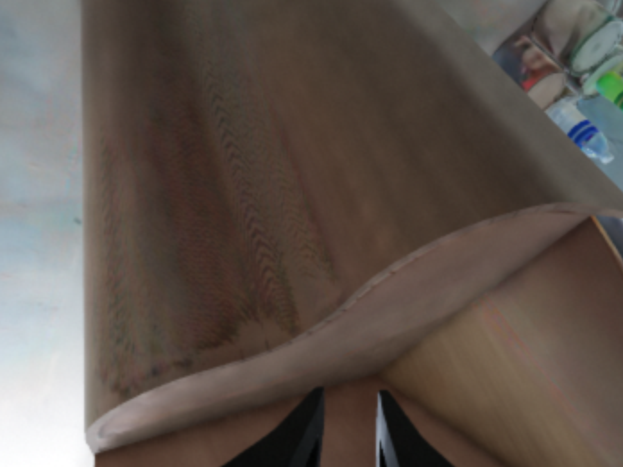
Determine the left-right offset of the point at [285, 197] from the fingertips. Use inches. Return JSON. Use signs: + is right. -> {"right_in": -3.0}
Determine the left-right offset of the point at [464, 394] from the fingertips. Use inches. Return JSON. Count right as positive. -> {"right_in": 5.2}
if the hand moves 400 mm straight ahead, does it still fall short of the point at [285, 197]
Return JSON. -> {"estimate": false}
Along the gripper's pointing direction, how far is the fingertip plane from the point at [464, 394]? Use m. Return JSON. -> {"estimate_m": 0.270}
